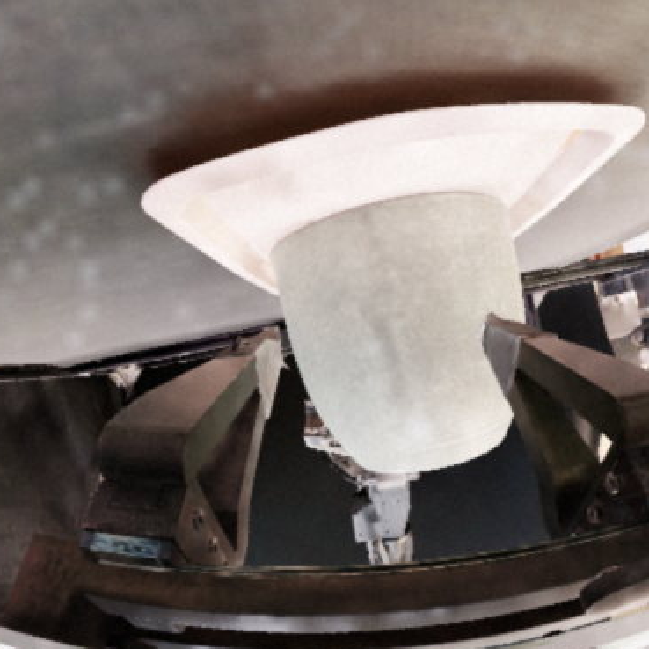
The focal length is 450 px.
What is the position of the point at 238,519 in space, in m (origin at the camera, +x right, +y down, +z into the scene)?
(-0.023, 0.051, 0.107)

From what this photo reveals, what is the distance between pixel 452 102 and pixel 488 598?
11.2 cm

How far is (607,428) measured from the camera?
0.259ft

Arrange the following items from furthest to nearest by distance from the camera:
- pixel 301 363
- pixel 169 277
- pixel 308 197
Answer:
pixel 169 277 → pixel 301 363 → pixel 308 197

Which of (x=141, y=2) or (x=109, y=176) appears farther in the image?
(x=109, y=176)

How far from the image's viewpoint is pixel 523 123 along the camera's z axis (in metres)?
0.095

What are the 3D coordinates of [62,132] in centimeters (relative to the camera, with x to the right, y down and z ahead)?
(-5.9, -4.3, 8.2)

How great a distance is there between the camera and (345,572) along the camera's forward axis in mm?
67

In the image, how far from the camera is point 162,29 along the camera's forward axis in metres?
0.061

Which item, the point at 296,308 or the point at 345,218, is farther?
the point at 296,308

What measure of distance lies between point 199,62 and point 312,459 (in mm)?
807

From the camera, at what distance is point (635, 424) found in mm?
72

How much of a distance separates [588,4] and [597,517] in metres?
0.110

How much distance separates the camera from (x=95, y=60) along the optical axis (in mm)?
64

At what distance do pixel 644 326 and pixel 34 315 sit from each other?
72.9 centimetres

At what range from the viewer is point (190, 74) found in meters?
0.076

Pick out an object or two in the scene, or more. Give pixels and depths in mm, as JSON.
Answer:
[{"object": "pale pink tray", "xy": [199, 199], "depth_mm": 130}, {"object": "grey rounded container", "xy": [370, 285], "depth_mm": 166}]

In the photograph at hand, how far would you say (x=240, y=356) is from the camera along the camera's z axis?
12.4 centimetres
